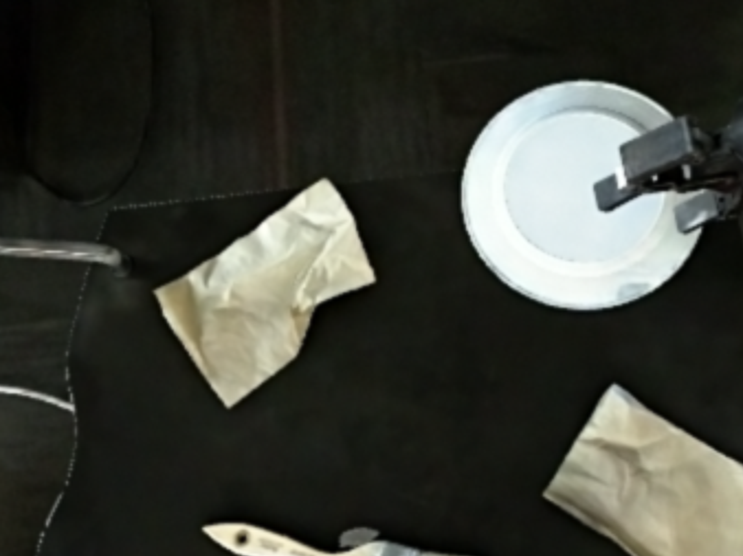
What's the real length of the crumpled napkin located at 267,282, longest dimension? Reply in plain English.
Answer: Taking its longest dimension, the crumpled napkin located at 267,282 measures about 15.3 cm.
